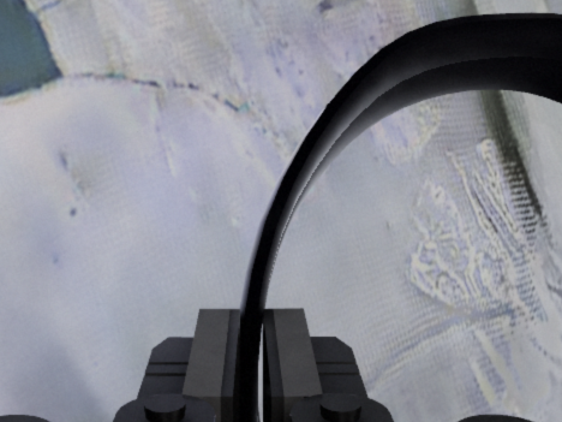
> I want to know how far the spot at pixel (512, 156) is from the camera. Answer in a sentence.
The picture puts the spot at pixel (512, 156) at a depth of 28.8 cm.
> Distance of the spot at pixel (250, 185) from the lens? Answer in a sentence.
The spot at pixel (250, 185) sits 22.5 cm from the camera.
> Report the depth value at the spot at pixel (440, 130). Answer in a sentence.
Measured from the camera, the spot at pixel (440, 130) is 26.5 cm away.
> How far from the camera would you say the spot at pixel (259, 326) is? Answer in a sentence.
The spot at pixel (259, 326) appears at a camera distance of 15.2 cm.
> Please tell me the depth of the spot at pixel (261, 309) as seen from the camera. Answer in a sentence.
Relative to the camera, the spot at pixel (261, 309) sits at a depth of 15.2 cm.
